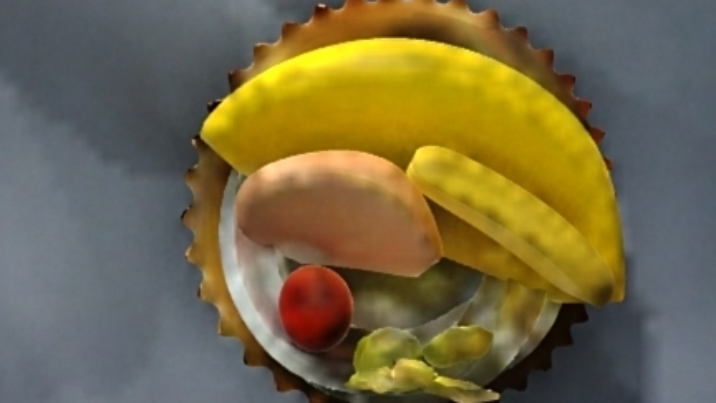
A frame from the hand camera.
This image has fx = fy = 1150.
> Does the cupcake @ column 403, row 151 lie beyond 20 centimetres of the camera?
No.
> What's the range from the camera to the surface at column 236, row 146?
15.9 centimetres.
> Depth of the surface at column 174, row 57 from the viewer?
21.0 centimetres.
> please estimate depth for the surface at column 231, row 296
17.3 centimetres.
> Tell me the distance from the viewpoint to the surface at column 426, row 247.
15.2 centimetres.
> Along the viewing direction, how far away is the surface at column 317, row 375?
16.4 centimetres.
> What's the distance from my viewpoint to the surface at column 436, row 181?
14.4 centimetres.
> Work out how far the surface at column 387, row 362 is from the camera's viewpoint.
15.1 centimetres.
